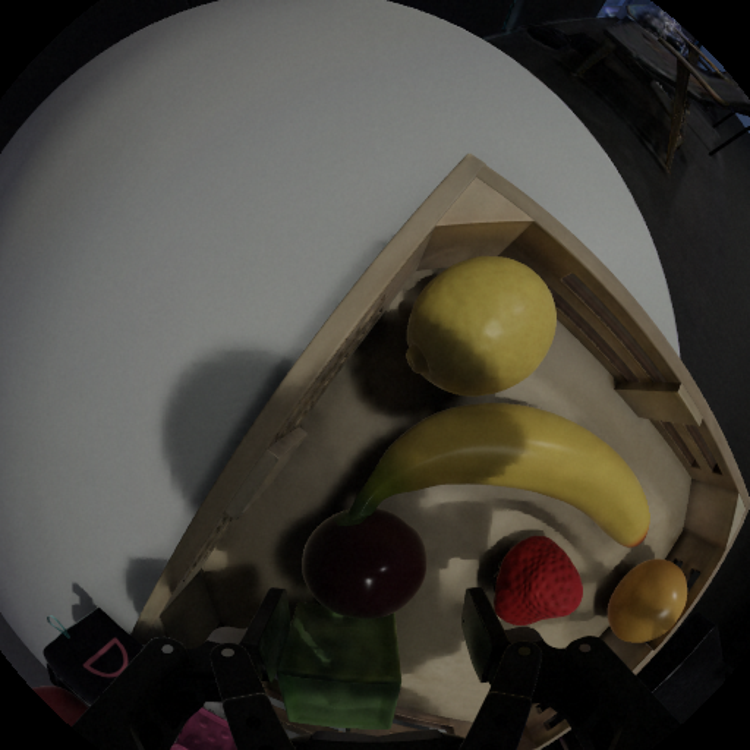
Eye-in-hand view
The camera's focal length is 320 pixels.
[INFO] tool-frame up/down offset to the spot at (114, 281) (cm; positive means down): -15.6
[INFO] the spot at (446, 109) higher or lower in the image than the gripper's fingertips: higher
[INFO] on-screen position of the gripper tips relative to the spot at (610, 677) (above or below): above
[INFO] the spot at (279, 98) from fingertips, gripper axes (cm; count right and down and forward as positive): -6.5, -28.2, 3.0
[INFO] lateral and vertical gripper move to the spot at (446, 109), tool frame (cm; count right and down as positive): 4.5, -26.8
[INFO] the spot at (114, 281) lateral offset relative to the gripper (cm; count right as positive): -16.5
